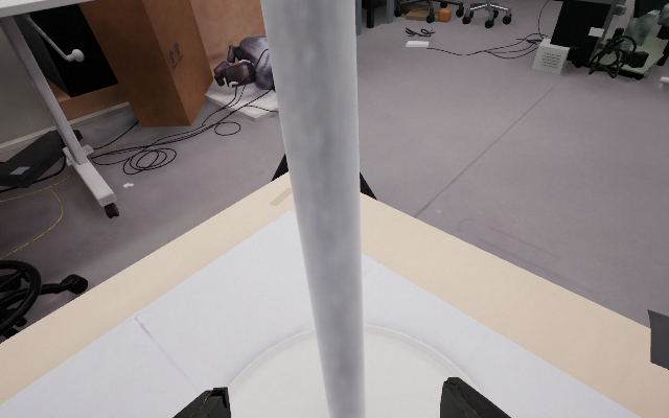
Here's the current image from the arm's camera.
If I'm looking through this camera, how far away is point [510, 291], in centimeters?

38.2

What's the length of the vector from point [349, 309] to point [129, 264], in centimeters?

138.4

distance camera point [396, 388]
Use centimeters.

28.0

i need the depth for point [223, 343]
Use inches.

12.9

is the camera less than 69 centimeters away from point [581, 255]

No.

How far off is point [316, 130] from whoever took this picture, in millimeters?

84

